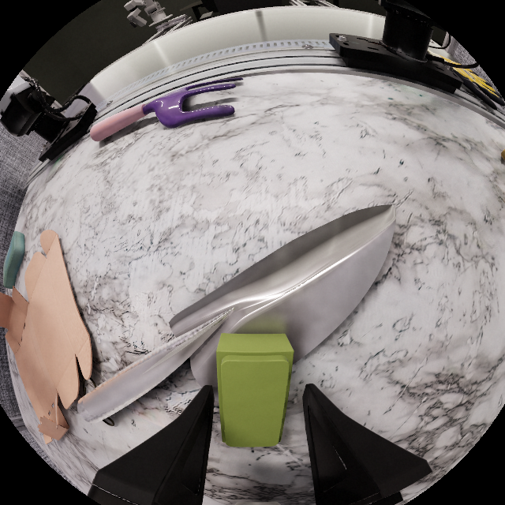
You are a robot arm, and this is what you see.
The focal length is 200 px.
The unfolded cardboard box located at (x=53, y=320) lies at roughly 14.2 cm from the camera.
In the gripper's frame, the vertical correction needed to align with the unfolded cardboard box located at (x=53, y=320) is 1.2 cm down.
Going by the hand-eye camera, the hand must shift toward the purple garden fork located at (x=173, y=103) up.
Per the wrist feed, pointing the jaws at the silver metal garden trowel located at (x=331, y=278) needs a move up.
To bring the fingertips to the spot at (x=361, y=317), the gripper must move 5.9 cm to the right, 3.7 cm up and 1.8 cm forward.
